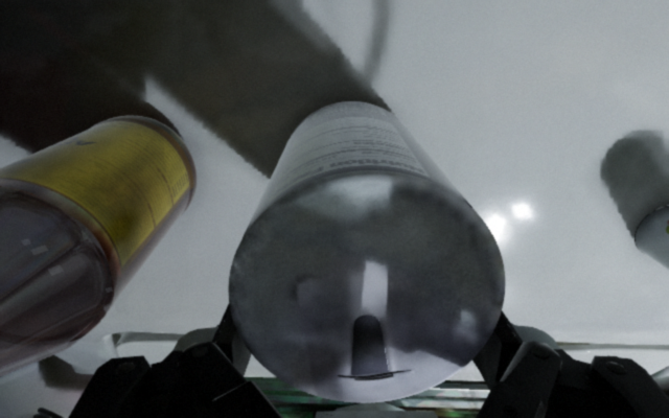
Please check if the salt canister's width goes beyond 4 cm. (Y/N) Y
What's the distance from my viewpoint to the salt canister? Tell me briefly. Roughly 11.6 cm from the viewpoint.
